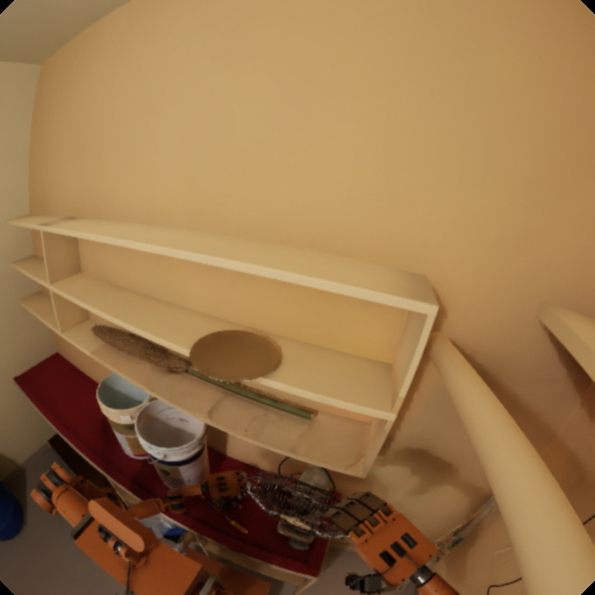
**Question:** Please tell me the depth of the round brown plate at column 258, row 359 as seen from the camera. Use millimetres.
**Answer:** approximately 788 millimetres

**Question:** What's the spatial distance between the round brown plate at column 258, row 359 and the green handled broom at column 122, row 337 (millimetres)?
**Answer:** approximately 775 millimetres

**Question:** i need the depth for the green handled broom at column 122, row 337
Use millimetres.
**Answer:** approximately 1128 millimetres

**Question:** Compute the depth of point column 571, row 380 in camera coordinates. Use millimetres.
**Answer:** approximately 636 millimetres

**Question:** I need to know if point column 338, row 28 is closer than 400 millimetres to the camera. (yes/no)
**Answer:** no

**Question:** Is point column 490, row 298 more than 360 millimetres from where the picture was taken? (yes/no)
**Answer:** yes

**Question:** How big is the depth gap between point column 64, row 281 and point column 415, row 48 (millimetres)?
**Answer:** approximately 586 millimetres

